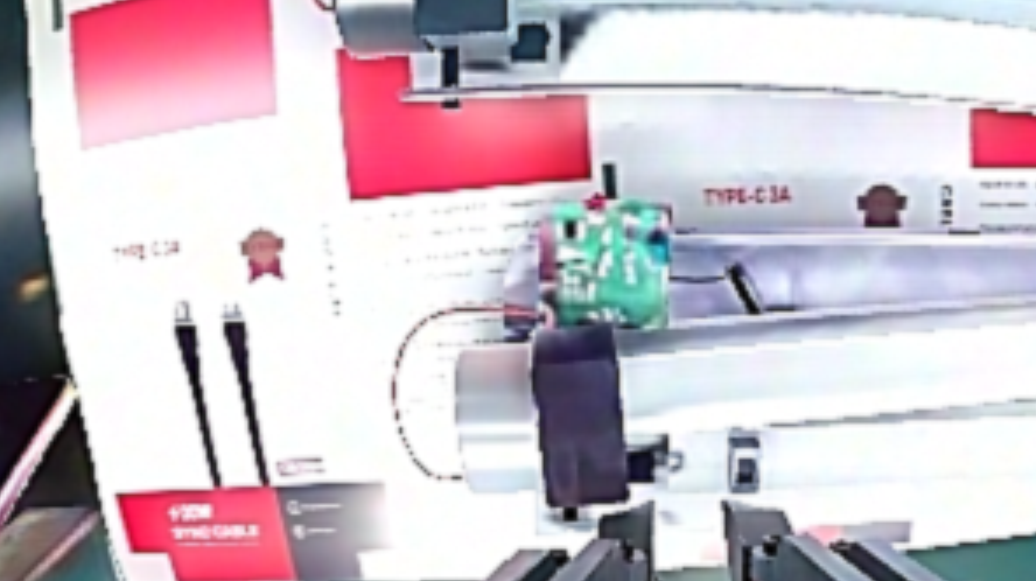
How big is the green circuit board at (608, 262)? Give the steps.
Real span ≈ 4.1 cm
Edges: (539, 262), (667, 262)
Span in pixels = 667 - 539 = 128 px
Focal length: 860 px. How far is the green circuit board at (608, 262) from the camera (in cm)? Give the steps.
Distance = focal length * real span / span in pixels = 860 * 4.1 / 128 = 27.5 cm
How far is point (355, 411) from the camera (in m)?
0.320
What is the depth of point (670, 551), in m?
0.345
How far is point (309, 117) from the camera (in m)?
0.284
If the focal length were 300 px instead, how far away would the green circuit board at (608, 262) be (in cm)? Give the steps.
Distance = focal length * real span / span in pixels = 300 * 4.1 / 128 = 9.6 cm
